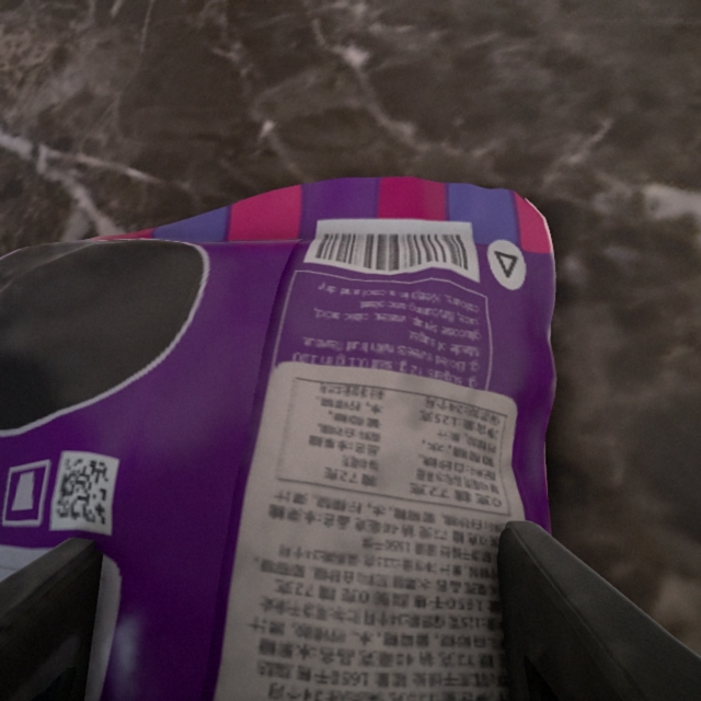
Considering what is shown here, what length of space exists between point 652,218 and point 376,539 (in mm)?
97

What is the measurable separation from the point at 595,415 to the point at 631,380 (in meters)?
0.011

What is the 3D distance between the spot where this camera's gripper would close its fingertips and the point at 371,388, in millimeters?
27

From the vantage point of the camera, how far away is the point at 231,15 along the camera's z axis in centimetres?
17.6

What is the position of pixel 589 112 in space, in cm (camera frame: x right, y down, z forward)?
(6.0, -5.9, 13.9)

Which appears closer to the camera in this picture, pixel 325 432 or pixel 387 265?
pixel 325 432

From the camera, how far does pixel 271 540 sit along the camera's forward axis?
0.075 meters

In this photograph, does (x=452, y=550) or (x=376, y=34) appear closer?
(x=452, y=550)

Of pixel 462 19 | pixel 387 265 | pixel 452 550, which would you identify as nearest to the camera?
pixel 452 550

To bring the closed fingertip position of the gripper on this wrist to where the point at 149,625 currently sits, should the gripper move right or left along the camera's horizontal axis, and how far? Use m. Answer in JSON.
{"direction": "left", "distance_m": 0.019}

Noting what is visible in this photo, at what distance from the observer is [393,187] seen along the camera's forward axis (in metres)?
0.114

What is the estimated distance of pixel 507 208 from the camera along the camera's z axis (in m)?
0.115

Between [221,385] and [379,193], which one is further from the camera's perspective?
[379,193]

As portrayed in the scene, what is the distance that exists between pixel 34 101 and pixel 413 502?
179mm

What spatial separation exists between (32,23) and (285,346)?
184 millimetres

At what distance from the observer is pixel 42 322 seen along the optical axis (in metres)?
0.099

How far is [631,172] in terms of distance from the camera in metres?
0.130

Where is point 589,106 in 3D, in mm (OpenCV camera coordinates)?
(60, -61, 139)

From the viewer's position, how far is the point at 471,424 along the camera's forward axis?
0.093m

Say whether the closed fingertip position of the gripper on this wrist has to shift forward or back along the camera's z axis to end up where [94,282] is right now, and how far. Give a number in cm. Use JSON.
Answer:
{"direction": "forward", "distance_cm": 1.8}

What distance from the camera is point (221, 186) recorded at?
0.498 ft

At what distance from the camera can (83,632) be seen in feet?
0.236

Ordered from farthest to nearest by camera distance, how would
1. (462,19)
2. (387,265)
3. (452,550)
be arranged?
(462,19) > (387,265) > (452,550)

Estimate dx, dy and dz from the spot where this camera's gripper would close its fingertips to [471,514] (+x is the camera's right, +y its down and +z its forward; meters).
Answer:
(0.026, -0.006, 0.002)

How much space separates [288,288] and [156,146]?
0.094m

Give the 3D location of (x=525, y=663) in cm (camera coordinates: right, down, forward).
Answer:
(2.2, 3.9, 7.0)

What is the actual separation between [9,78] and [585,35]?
0.180 metres
